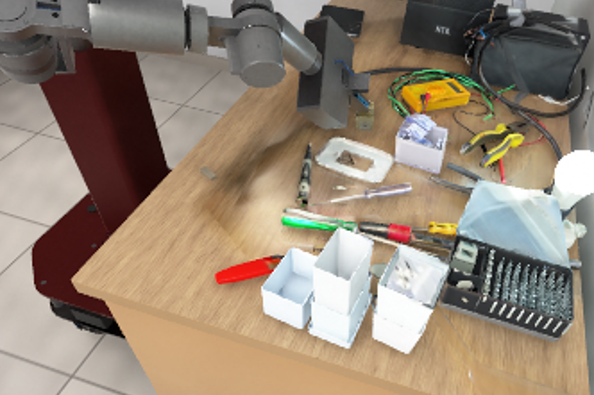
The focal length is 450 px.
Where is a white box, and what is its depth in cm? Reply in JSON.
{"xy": [396, 302], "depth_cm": 50.0}
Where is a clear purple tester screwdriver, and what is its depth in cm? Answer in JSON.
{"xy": [407, 190], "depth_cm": 73.4}
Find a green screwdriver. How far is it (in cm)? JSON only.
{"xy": [306, 220], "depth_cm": 65.5}
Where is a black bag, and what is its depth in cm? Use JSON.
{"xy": [544, 56], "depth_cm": 95.2}
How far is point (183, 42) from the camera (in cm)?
48.7
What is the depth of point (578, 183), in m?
0.590
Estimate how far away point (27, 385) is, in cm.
122.2
